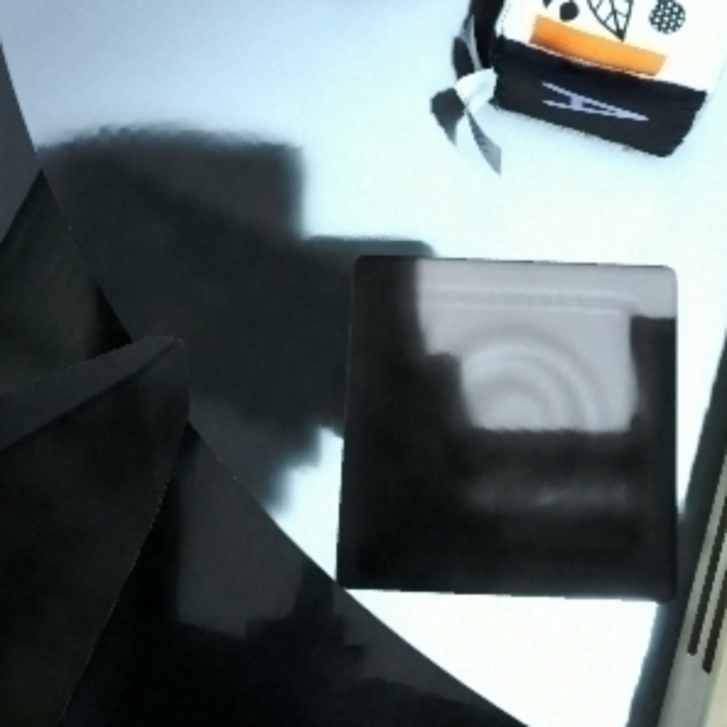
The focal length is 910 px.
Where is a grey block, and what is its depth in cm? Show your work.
Location: (575, 445)
Edges: (505, 596), (519, 260)
Span in pixels = sqrt((519 - 505)^2 + (596 - 260)^2) = 336 px
Actual span: about 5.3 cm
Distance from the camera = focal length * actual span / span in pixels = 910 * 5.3 / 336 = 14.4 cm
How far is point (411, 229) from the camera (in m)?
0.37
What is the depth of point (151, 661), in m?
1.01
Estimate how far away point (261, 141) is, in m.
0.37
